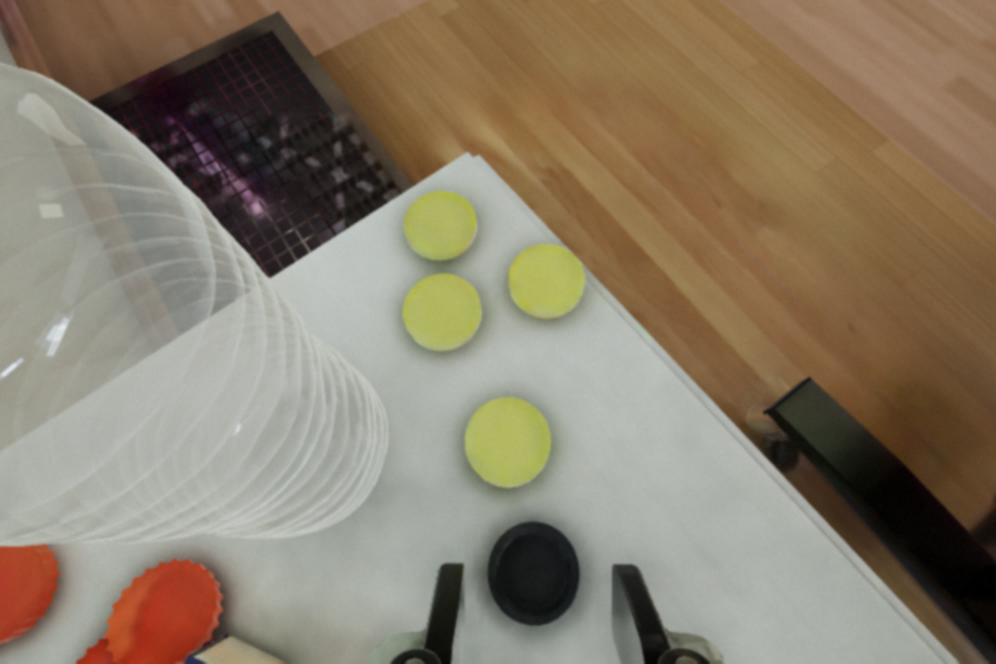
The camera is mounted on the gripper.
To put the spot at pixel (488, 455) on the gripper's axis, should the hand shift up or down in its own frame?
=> up
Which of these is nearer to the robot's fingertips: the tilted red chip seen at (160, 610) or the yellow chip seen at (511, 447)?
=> yellow chip
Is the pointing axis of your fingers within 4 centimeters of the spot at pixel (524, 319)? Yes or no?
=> No.
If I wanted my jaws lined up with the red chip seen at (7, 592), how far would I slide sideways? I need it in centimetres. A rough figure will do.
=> left 18
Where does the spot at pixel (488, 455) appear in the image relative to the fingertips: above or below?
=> Above.
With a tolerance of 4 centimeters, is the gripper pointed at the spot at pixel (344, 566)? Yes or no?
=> No.
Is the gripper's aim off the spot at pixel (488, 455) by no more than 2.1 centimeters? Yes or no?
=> No.
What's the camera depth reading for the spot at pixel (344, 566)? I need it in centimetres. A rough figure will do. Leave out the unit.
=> 20
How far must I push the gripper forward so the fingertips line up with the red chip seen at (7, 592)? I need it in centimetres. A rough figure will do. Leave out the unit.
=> 2
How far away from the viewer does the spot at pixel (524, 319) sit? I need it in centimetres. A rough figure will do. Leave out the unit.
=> 23
